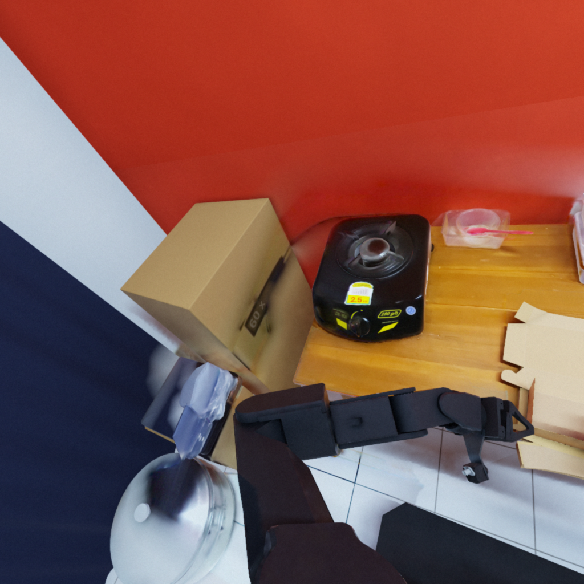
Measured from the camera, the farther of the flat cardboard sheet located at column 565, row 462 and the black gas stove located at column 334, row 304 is the black gas stove.
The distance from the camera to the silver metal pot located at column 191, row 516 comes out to 1232 mm.
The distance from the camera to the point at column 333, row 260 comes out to 959 mm.
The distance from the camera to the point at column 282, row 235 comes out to 1299 mm.
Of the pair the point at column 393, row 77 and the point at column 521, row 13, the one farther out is the point at column 393, row 77.
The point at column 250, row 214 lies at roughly 1158 mm from the camera.
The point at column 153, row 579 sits 1157 mm from the camera.
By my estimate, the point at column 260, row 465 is 421 mm from the camera.
